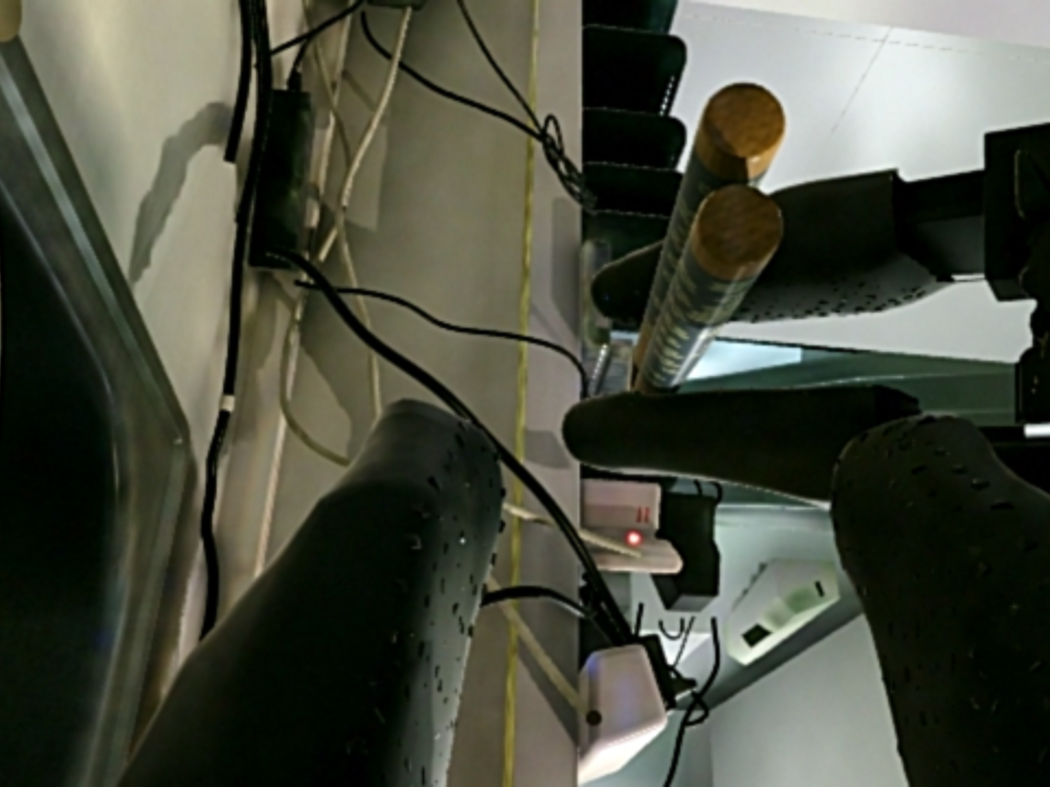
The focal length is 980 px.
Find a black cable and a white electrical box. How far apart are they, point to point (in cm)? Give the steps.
Black cable: at (508, 591), depth: about 55.6 cm
White electrical box: at (628, 711), depth: about 58.3 cm
Offset across the image: about 10.5 cm
Depth offset = 58.3 - 55.6 = 2.7 cm
Total distance = sqrt(offset across the image^2 + depth offset^2) = sqrt(10.5^2 + 2.7^2) = 10.8 cm
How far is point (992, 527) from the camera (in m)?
0.07
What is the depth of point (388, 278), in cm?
78.4
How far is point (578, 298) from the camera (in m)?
0.76
